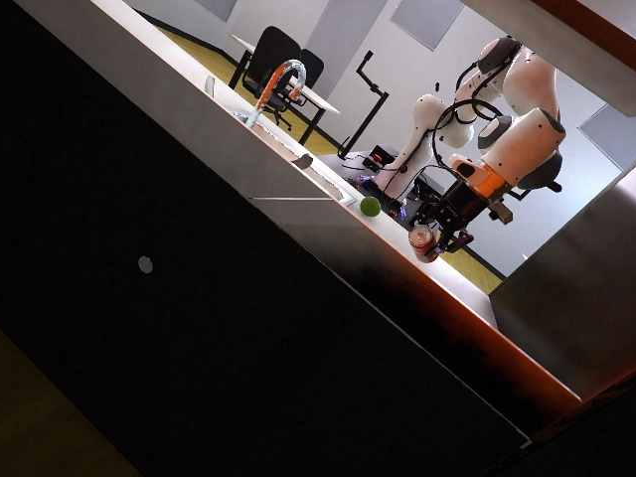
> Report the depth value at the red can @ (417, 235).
75.8cm
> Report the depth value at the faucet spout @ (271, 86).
67.3cm
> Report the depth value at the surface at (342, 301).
62.1cm
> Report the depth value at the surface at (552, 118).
60.5cm
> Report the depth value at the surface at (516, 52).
89.5cm
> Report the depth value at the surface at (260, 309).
68.7cm
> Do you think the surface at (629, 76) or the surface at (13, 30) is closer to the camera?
the surface at (629, 76)
